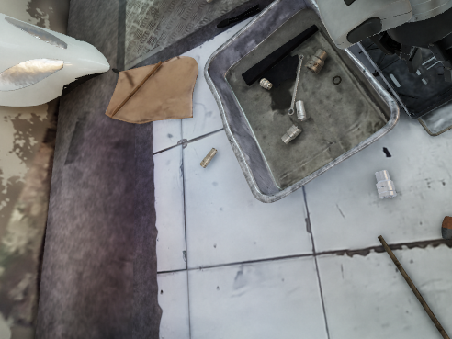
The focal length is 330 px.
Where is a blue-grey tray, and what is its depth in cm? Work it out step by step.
Position in the image: (349, 129)
Opposite edges: (230, 145), (350, 51)
Size in pixels = √((350 − 230)² + (145 − 51)²) = 152 px
Physical size ≈ 30.1 cm
Distance = focal length × physical size ÷ size in pixels = 330 × 30.1 ÷ 152 = 65.3 cm
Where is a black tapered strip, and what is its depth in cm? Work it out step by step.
Position in the image: (256, 70)
Opposite edges: (244, 81), (317, 26)
Size in pixels = √((317 − 244)² + (81 − 26)²) = 91 px
Physical size ≈ 19.3 cm
Distance = focal length × physical size ÷ size in pixels = 330 × 19.3 ÷ 91 = 70.0 cm
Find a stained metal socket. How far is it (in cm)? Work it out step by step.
Position in the image: (314, 60)
Opposite edges: (310, 70), (324, 50)
Size in pixels = √((324 − 310)² + (70 − 50)²) = 24 px
Physical size ≈ 4.7 cm
Distance = focal length × physical size ÷ size in pixels = 330 × 4.7 ÷ 24 = 64.6 cm
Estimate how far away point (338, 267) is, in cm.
56.0
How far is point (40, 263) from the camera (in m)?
1.047
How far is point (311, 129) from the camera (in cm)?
64.8
